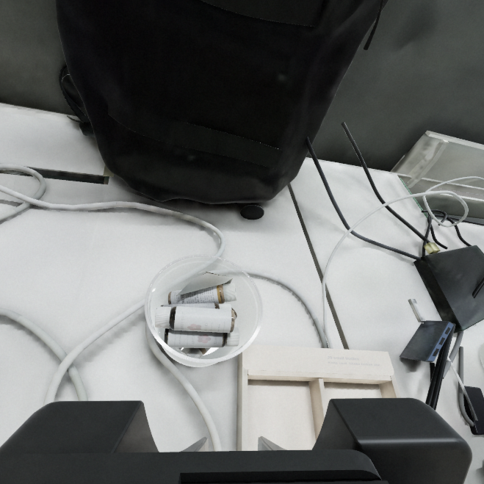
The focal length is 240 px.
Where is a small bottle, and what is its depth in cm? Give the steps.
Location: (215, 322)
Opposite edges: (169, 317), (235, 321)
Size in pixels = √((235 − 169)² + (321 − 317)²) = 66 px
Real size ≈ 6.4 cm
Distance = focal length × real size / size in pixels = 240 × 6.4 / 66 = 23.3 cm
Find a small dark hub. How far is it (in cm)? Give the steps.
Location: (419, 344)
Opposite edges: (415, 333), (440, 349)
Size in pixels = √((440 − 415)² + (349 − 333)²) = 30 px
Real size ≈ 4.2 cm
Distance = focal length × real size / size in pixels = 240 × 4.2 / 30 = 33.6 cm
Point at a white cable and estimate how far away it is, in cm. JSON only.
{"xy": [15, 317], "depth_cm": 23.7}
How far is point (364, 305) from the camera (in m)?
0.390
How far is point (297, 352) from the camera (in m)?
0.279
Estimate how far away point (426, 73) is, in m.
0.469
